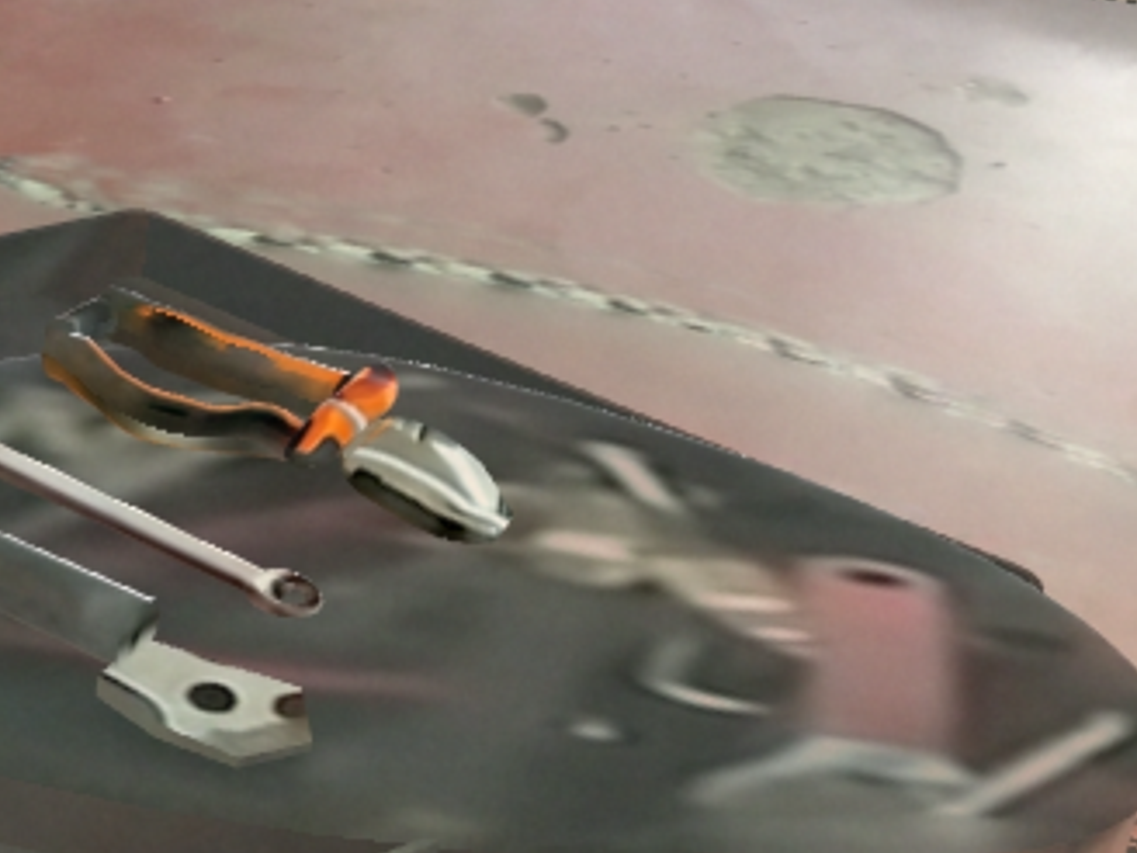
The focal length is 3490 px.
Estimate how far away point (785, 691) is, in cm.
125.6
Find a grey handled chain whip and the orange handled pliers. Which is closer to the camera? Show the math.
Grey handled chain whip: pixel (275, 722), depth ~ 120.4 cm
Orange handled pliers: pixel (424, 459), depth ~ 133.9 cm
Depths: 120.4 < 133.9
Closer: grey handled chain whip
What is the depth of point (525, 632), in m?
1.269
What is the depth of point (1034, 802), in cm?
121.9
